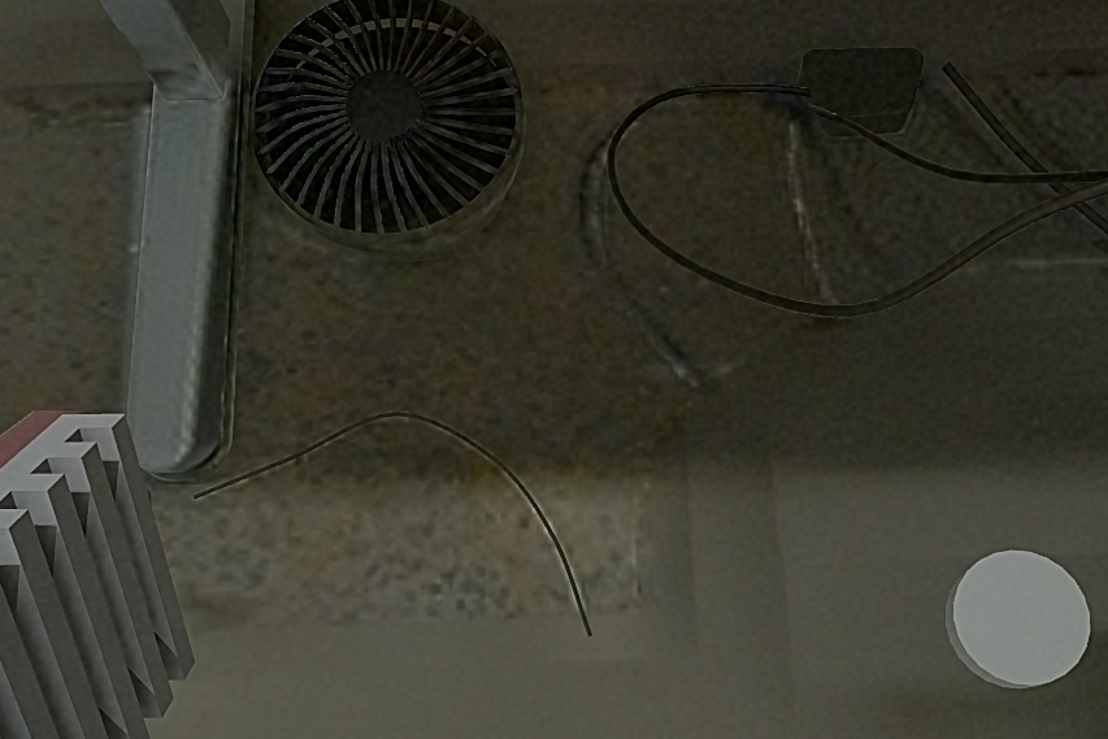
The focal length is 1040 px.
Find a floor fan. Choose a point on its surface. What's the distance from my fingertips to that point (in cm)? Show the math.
Where the fingertips would meet: at (675, 535), depth ≈ 7.2 cm
Floor fan: at (357, 144), depth ≈ 77.2 cm
Ahead = object depth − fingertip depth = 77.2 − 7.2 = 70.0 cm
Right of the fingertips ≈ -21.4 cm
Down from the fingertips ≈ -26.6 cm
Total distance = √(ahead² + right² + down²) = √(70.0² + (-21.4)² + (-26.6)²) = 77.9 cm
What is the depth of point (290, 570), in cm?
76.3
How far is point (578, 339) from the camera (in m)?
0.819
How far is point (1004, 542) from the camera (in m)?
0.771
